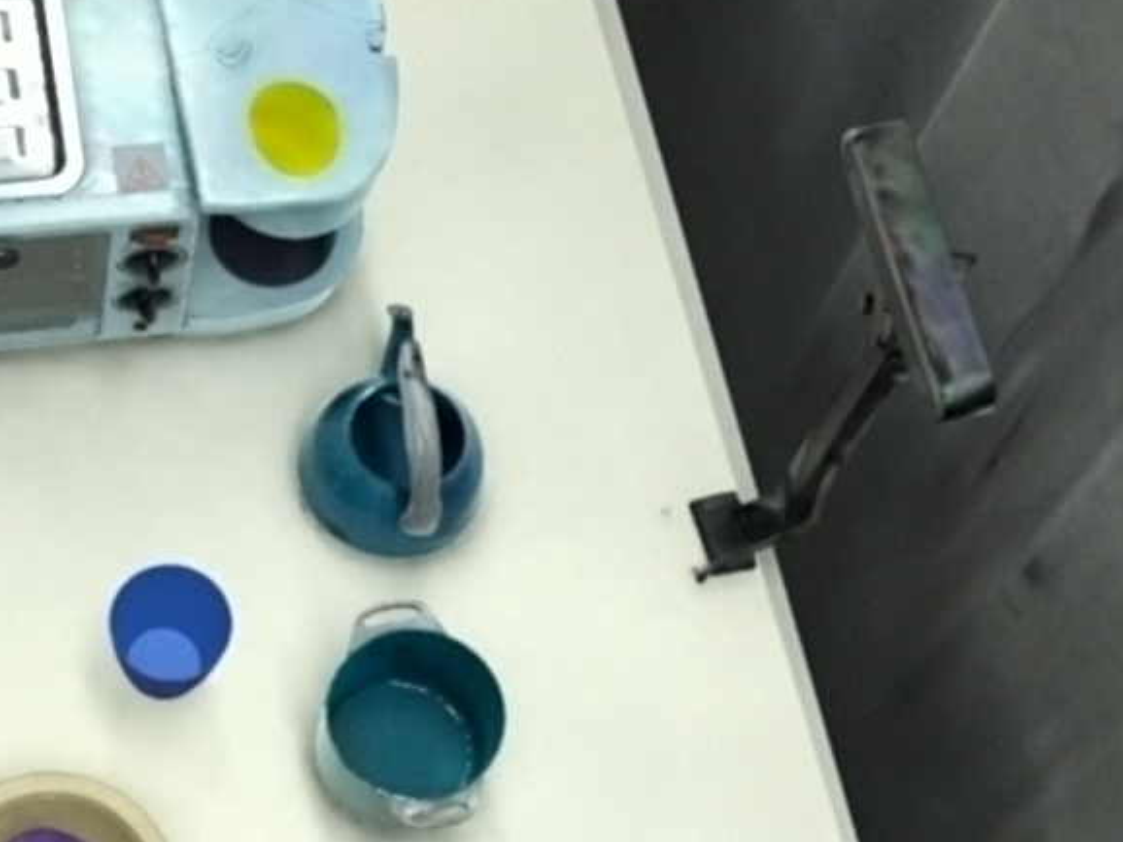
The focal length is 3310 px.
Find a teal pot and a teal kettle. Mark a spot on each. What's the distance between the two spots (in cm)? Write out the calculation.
Teal pot: at (418, 730), depth ~ 212.7 cm
Teal kettle: at (395, 452), depth ~ 217.7 cm
Gap across the image ~ 18.5 cm
Depth gap = 217.7 - 212.7 = 5.0 cm
Straight-line distance = sqrt(gap across the image**2 + depth gap**2) = sqrt(18.5**2 + 5.0**2) = 19.2 cm
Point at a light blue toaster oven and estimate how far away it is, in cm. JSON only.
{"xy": [243, 179], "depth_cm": 199.4}
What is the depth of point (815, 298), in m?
2.544
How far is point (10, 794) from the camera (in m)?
2.056
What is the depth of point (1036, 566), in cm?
215.2
